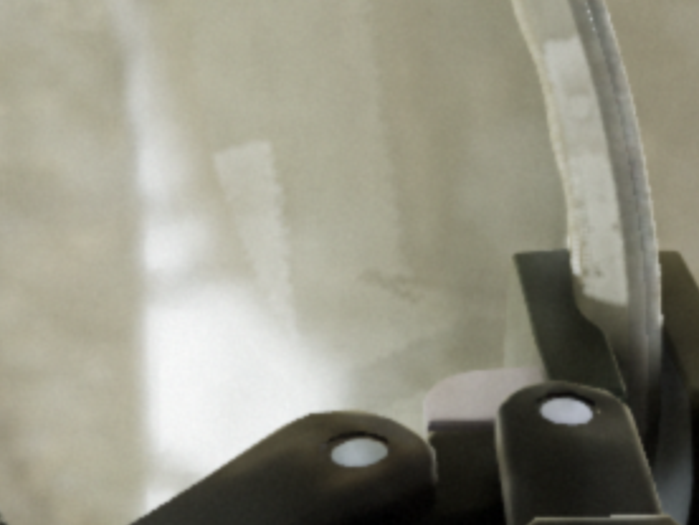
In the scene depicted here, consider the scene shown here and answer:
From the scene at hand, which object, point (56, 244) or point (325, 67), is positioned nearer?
point (325, 67)

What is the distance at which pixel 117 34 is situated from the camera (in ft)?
0.860

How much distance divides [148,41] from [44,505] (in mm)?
86

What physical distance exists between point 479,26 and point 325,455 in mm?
94

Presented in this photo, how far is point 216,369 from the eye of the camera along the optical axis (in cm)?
26.5

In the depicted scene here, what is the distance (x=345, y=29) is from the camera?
0.717ft

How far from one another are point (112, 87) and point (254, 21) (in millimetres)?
43

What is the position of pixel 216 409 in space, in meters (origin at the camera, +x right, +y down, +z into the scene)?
(-0.024, 0.027, 0.263)

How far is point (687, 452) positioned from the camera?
0.455ft

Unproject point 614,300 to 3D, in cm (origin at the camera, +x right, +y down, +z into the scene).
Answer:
(2.7, 0.4, 14.4)

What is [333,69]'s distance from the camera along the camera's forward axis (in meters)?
0.223

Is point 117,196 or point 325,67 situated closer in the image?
point 325,67

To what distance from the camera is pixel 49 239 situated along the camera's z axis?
0.273m

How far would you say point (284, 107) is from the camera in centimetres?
23.5

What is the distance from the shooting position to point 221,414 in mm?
262

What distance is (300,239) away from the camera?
0.792ft

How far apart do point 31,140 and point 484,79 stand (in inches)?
4.14

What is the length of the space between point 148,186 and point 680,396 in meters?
0.151

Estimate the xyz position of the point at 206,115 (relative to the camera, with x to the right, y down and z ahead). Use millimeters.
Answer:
(-25, -26, 252)

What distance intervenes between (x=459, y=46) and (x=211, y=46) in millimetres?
59

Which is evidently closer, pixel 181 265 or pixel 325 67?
pixel 325 67
